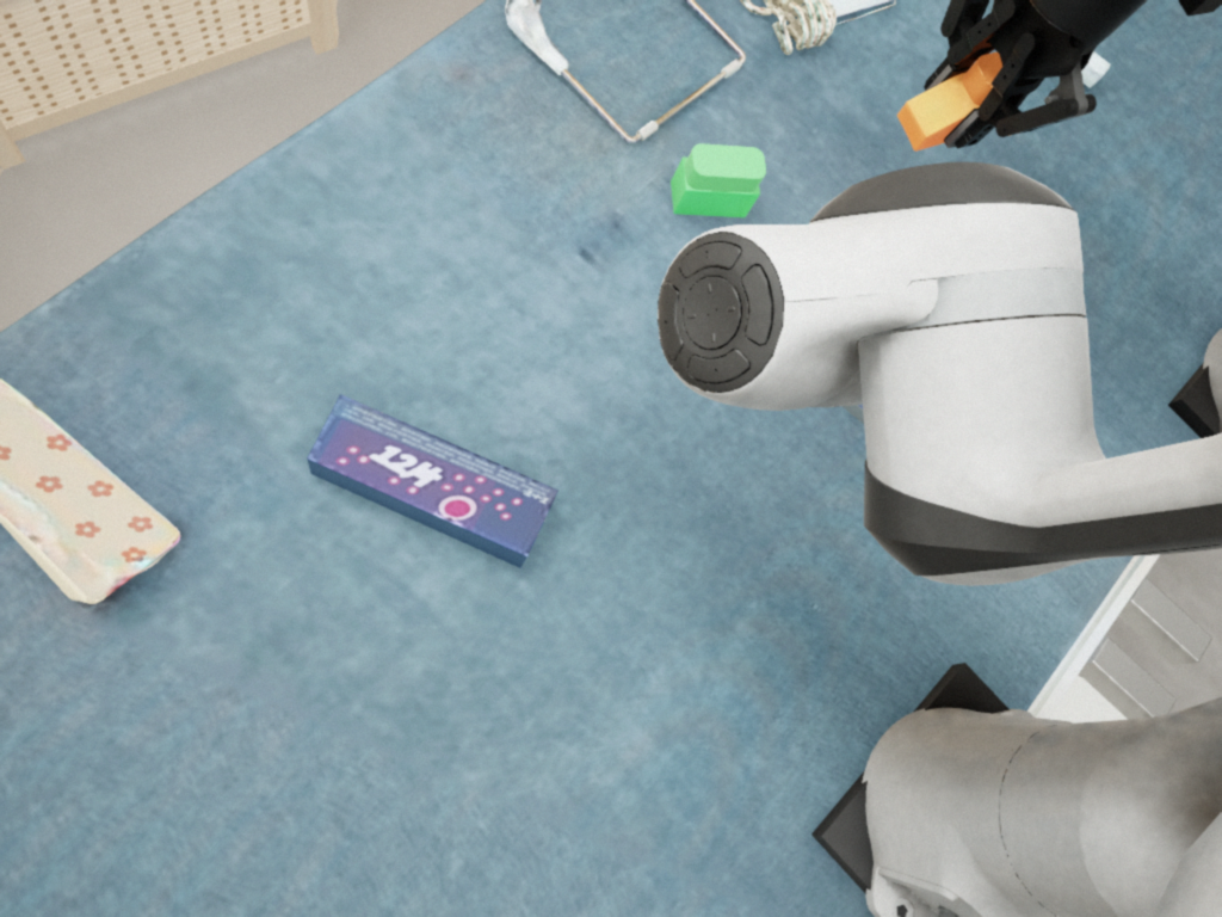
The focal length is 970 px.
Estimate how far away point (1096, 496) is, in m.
0.341
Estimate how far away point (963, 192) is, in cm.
39.4
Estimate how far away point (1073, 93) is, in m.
0.611
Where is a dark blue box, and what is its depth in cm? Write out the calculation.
Position in the image: (476, 502)
Endpoints: (321, 430), (540, 529)
Size in the image = sqrt((540 - 321)**2 + (529 - 430)**2) = 240 px
Actual size ~ 16.1 cm
Distance from the camera = focal length * actual size / size in the image = 970 * 16.1 / 240 = 65.1 cm
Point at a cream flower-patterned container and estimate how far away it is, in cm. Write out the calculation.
Position in the image: (96, 554)
Endpoints: (18, 542), (93, 456)
Size in the image = sqrt((93 - 18)**2 + (542 - 456)**2) = 114 px
Actual size ~ 7.0 cm
Distance from the camera = focal length * actual size / size in the image = 970 * 7.0 / 114 = 59.6 cm
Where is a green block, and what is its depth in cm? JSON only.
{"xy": [727, 184], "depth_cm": 76.3}
